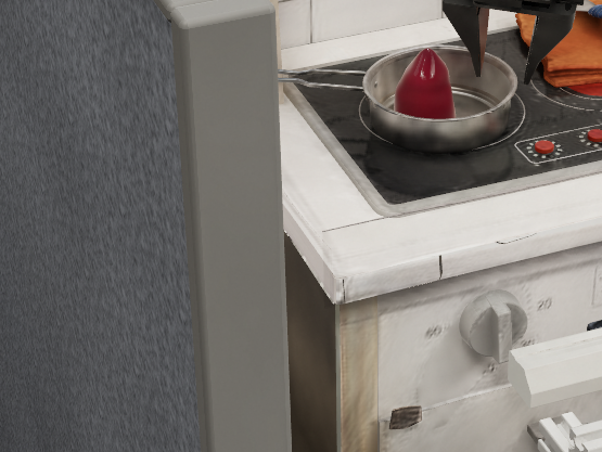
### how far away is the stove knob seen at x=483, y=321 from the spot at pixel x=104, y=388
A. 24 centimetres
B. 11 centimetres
A

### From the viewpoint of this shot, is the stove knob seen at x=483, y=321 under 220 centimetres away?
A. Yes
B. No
A

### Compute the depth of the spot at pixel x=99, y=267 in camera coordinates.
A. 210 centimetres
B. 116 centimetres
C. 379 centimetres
B

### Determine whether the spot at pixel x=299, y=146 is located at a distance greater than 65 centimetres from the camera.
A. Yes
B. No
A

